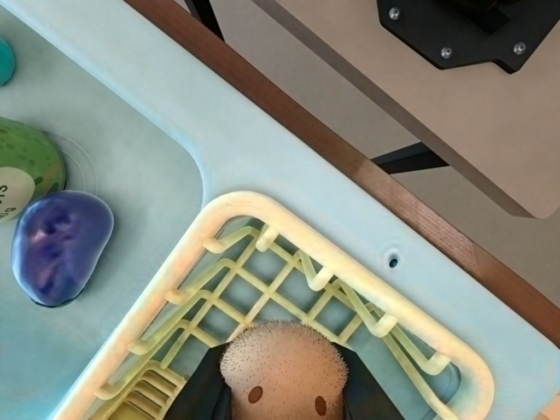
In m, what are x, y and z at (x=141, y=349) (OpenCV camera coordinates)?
(-0.052, 0.052, 0.082)

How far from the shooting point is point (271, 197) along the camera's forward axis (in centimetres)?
8.3

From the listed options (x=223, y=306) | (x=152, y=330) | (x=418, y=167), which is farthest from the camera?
(x=418, y=167)

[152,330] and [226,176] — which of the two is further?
[152,330]

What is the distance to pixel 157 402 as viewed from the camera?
0.415 ft

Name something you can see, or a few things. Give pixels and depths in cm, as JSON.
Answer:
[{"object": "yellow dish rack", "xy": [476, 401], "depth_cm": 8.2}, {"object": "brown spotted toy", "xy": [304, 383], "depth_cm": 6.9}, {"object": "purple eggplant", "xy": [51, 236], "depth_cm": 10.5}]

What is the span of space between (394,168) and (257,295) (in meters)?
0.416

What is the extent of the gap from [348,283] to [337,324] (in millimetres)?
82

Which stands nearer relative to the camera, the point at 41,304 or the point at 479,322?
the point at 479,322

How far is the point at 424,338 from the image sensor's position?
0.080 metres

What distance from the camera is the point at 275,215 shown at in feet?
0.247

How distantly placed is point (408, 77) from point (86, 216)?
240mm

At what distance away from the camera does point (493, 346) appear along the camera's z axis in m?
0.088

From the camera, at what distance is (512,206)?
192 millimetres

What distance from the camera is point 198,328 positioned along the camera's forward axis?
0.137 meters

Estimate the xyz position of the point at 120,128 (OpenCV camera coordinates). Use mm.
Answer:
(-101, -51, 138)

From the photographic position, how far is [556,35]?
171 mm

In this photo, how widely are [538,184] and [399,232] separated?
7.82 inches
